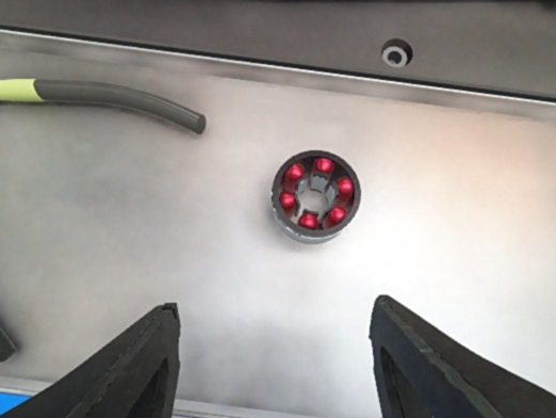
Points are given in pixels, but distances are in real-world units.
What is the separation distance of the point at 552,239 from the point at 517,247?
0.68 inches

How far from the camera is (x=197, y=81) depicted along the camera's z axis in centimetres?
17.4

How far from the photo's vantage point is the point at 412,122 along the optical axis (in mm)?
169

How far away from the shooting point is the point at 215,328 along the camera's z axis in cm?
14.8

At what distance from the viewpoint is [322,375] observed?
0.470 feet

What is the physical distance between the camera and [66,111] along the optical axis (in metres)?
0.171

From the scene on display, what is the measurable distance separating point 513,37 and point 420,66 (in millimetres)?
47

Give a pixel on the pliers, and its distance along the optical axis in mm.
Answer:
[136, 98], 160 mm

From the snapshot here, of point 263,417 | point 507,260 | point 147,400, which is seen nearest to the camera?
point 147,400

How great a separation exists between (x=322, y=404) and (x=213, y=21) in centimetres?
17.4

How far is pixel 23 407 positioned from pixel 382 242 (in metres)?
0.135

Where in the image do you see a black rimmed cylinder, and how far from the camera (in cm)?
(303, 231), 13.3 cm

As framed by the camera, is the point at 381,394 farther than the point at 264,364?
No

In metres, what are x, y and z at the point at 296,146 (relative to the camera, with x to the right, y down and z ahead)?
(0.009, -0.029, 0.166)

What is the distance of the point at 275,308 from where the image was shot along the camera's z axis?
0.491 ft

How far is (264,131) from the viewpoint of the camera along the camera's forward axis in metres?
0.168

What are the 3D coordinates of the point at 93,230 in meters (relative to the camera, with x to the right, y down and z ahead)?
(-0.082, 0.010, 0.158)

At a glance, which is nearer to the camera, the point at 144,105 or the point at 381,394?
the point at 381,394

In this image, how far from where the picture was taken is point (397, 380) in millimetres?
83
